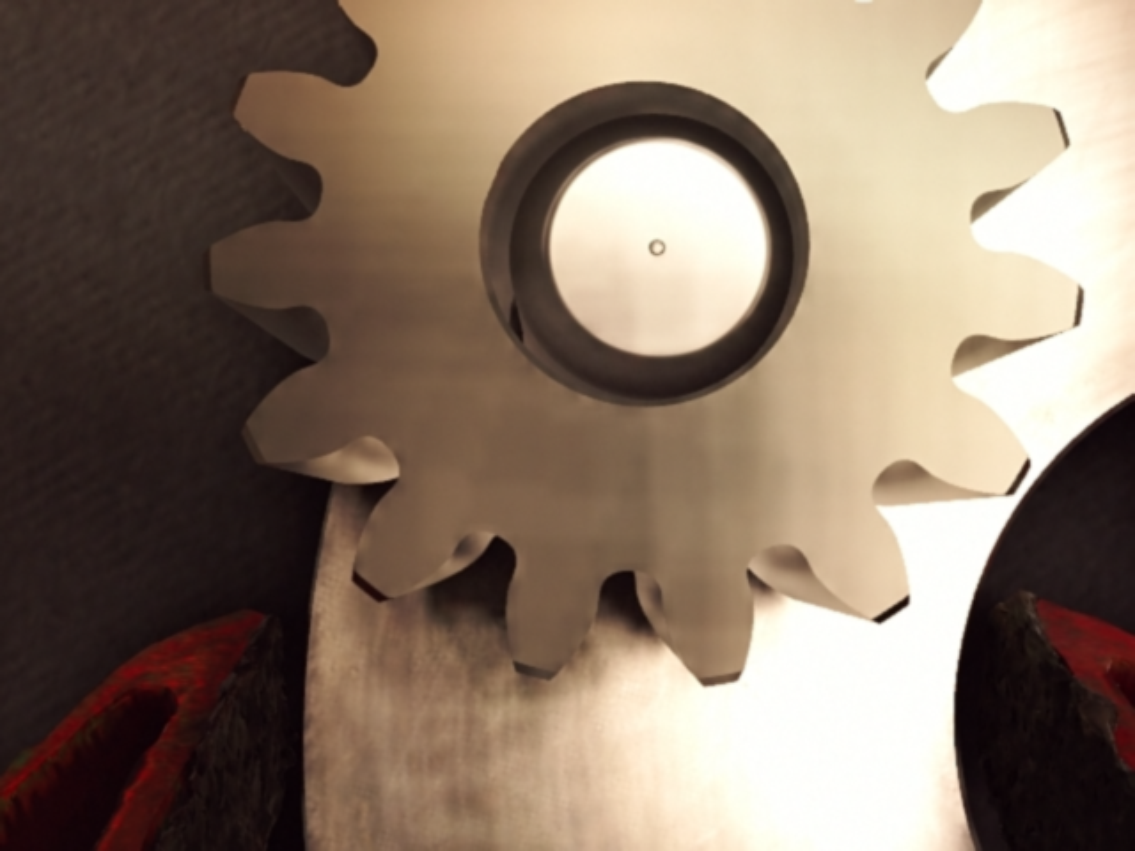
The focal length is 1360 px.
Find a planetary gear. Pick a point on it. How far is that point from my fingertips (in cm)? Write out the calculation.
Where the fingertips would meet: at (630, 732), depth ~ 9.2 cm
Planetary gear: at (421, 197), depth ~ 6.5 cm
Forward = object depth - fingertip depth = 6.5 - 9.2 = -2.7 cm
Right of the fingertips ~ -1.1 cm
Down from the fingertips ~ -3.2 cm
Distance = sqrt(forward**2 + right**2 + down**2) = sqrt((-2.7)**2 + (-1.1)**2 + (-3.2)**2) = 4.3 cm
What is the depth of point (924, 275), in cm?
6.4
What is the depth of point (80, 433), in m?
0.10
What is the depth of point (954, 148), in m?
0.07
